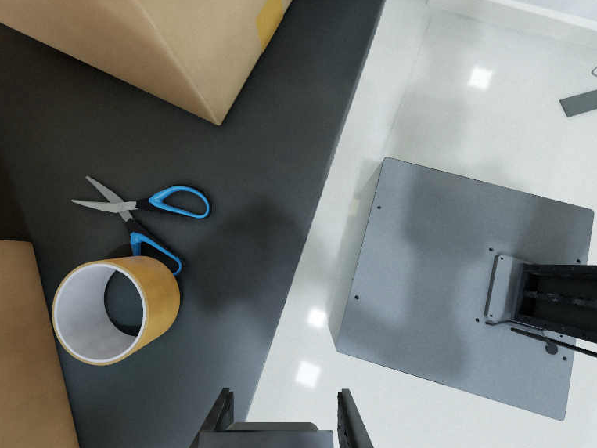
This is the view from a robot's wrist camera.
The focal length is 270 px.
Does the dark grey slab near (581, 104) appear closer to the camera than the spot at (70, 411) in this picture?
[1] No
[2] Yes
1
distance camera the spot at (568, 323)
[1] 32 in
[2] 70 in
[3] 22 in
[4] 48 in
3
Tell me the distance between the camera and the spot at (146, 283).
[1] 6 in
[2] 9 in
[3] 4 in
2
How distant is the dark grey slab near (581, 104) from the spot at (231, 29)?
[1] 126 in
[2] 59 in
2
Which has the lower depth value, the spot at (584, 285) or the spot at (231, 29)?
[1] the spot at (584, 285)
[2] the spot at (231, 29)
2
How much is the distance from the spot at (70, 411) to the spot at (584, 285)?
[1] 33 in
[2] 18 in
1
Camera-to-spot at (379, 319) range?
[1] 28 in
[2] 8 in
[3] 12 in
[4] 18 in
1
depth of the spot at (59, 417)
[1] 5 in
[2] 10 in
2
